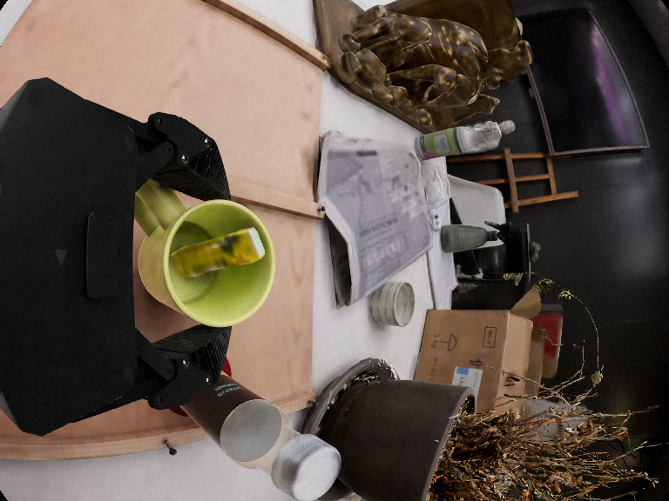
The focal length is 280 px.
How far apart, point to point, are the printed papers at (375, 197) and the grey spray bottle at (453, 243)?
About 0.363 m

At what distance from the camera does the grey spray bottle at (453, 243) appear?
About 0.760 m

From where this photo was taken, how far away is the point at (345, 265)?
About 0.457 m

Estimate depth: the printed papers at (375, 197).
About 0.522 m

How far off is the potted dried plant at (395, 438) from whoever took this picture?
About 0.295 m

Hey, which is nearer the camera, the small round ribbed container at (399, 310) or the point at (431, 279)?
The small round ribbed container at (399, 310)

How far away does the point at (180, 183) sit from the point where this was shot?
About 0.136 m

